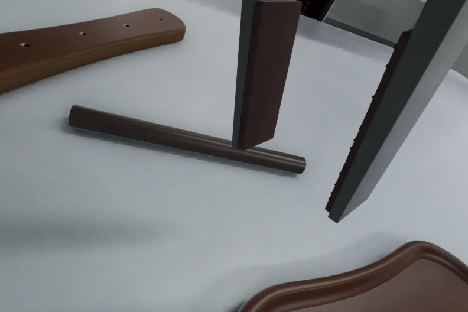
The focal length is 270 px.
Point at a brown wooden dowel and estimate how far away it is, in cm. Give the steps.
Location: (220, 147)
Edge pixels: (69, 115), (305, 163)
Size in the image = √((305 − 69)² + (163 − 115)²) = 241 px
True size ≈ 17.6 cm
Depth = focal length × true size / size in the image = 270 × 17.6 / 241 = 19.7 cm
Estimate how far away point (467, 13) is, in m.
0.051
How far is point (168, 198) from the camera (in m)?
0.172
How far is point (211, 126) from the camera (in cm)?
23.1
